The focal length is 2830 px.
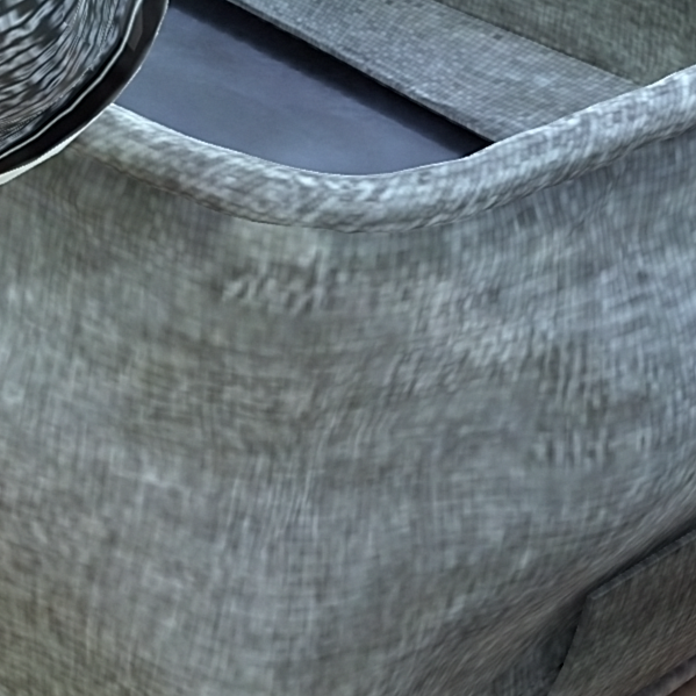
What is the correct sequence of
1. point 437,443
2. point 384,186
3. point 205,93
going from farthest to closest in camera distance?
point 205,93
point 437,443
point 384,186

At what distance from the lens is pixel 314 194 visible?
1.121ft

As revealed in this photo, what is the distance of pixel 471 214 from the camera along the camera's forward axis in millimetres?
350

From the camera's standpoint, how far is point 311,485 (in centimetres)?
37.0

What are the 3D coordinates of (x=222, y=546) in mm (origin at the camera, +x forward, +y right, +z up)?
(373, -17, -26)

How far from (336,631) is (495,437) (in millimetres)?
34

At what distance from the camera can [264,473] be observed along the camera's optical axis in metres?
0.368

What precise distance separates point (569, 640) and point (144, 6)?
0.175 metres

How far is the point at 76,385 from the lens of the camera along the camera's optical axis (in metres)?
0.371

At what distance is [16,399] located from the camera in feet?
1.237

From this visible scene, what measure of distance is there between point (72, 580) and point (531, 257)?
79mm

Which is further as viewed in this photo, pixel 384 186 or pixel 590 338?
pixel 590 338

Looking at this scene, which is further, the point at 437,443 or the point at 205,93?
the point at 205,93

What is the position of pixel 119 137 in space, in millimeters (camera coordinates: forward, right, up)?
(353, -29, 26)

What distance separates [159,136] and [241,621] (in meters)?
0.068

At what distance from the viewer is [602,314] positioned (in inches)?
14.75

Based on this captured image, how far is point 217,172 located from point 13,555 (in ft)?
0.241

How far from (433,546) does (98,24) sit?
12.8 centimetres

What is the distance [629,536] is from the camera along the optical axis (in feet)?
1.297

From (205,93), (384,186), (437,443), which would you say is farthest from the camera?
(205,93)

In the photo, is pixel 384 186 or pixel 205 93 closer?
pixel 384 186

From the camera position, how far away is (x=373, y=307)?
350mm

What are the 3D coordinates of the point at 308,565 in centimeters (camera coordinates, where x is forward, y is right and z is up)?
(37.3, -0.5, -2.9)
